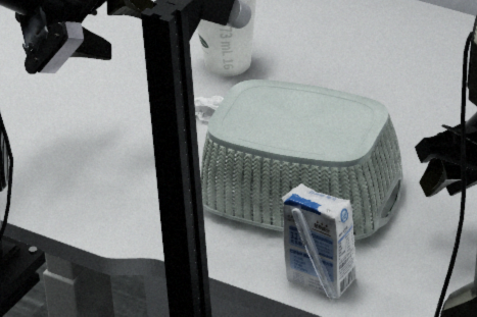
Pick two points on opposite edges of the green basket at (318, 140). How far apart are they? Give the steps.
True span ≈ 22.0 cm
Opposite edges: (204, 146), (402, 171)
Apparent span = √((402 − 204)² + (171 − 146)²) = 200 px
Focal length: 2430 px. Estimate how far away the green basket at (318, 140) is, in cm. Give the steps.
Distance from the camera = focal length × true span / apparent span = 2430 × 22.0 / 200 = 267.3 cm
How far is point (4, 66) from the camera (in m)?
2.95
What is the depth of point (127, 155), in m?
2.78
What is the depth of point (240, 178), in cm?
262.0
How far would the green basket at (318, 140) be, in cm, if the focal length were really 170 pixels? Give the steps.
Distance from the camera = focal length × true span / apparent span = 170 × 22.0 / 200 = 18.7 cm
